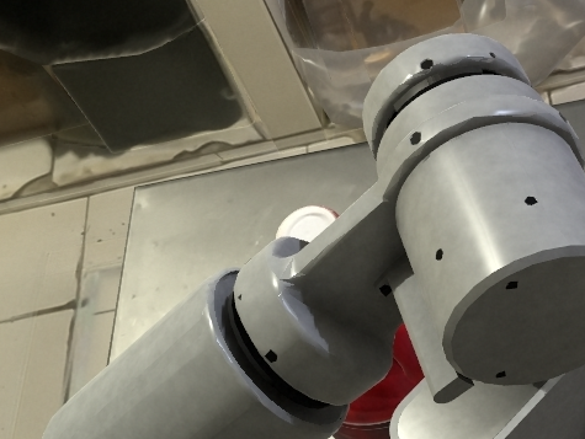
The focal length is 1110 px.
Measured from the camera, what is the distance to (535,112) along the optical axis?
1.085ft

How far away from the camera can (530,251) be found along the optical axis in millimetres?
293

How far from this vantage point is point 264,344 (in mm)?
359

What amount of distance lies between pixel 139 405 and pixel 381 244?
0.10 m

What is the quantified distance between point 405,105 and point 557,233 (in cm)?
7.9

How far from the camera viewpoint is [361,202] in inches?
13.79

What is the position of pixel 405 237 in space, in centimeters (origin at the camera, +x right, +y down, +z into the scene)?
(3.4, 0.6, 33.7)

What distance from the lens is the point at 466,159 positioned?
0.32 metres

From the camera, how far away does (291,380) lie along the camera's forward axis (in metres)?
0.36

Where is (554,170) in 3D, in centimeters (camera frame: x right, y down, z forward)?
(7.5, -1.4, 31.7)

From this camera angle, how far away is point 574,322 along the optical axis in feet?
1.03

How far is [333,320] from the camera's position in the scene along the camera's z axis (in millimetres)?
370

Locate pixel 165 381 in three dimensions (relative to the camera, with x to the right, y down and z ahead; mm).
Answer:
(-43, 55, 373)

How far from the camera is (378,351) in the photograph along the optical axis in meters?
0.38

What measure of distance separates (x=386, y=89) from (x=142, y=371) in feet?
0.42
